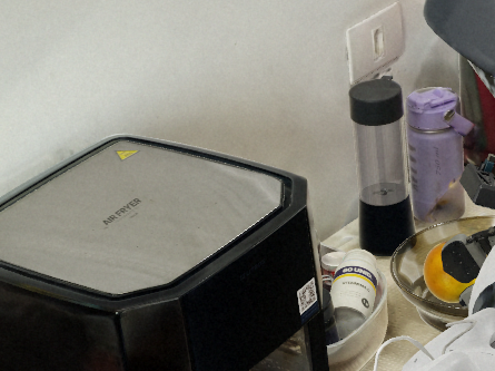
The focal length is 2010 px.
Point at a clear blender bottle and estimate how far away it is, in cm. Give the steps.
Location: (384, 227)
Endpoints: (358, 188), (408, 185)
Size in pixels = √((408 − 358)² + (188 − 185)²) = 50 px
Real size ≈ 6.9 cm
Distance from the camera = focal length × real size / size in pixels = 2010 × 6.9 / 50 = 277.4 cm
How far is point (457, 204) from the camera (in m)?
2.845
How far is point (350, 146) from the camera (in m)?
2.861
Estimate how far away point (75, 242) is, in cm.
209.4
